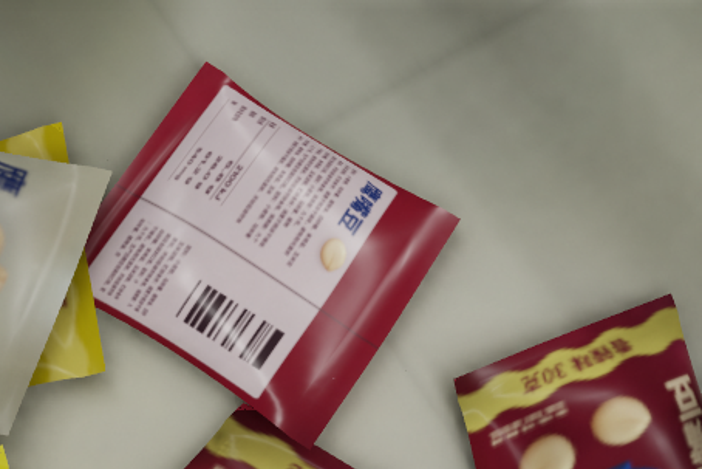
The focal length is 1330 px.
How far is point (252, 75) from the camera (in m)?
0.53
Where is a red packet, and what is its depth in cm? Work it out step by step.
Location: (217, 189)
Edge pixels: (130, 164), (386, 335)
Size in the image = sqrt((386 - 130)**2 + (335 - 164)**2) = 308 px
Actual size ~ 11.5 cm
Distance = focal length * actual size / size in the image = 1330 * 11.5 / 308 = 49.7 cm
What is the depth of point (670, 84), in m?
0.54
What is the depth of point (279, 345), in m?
0.47
